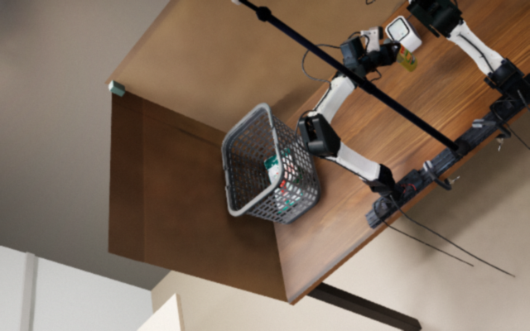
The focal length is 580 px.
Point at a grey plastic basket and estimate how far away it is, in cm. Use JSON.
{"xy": [315, 194], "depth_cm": 222.9}
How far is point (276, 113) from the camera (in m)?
2.622
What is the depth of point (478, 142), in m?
1.830
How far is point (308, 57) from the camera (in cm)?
245.2
